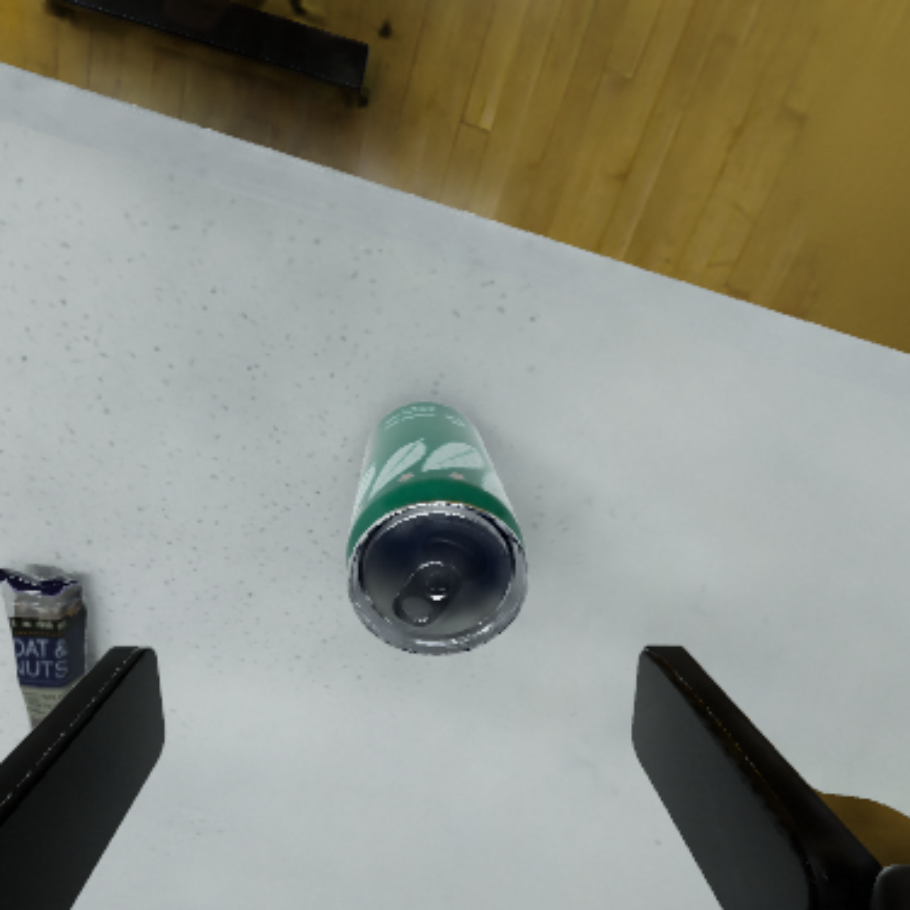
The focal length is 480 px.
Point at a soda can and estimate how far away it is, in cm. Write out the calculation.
Pixel: (470, 557)
Opposite edges: (350, 528), (519, 528)
Apparent size = 519 - 350 = 169 px
Real size: about 5.1 cm
Distance = focal length * real size / apparent size = 480 * 5.1 / 169 = 14.5 cm
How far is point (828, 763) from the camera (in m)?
0.314
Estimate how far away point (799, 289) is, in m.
1.039
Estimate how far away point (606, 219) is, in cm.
99.1
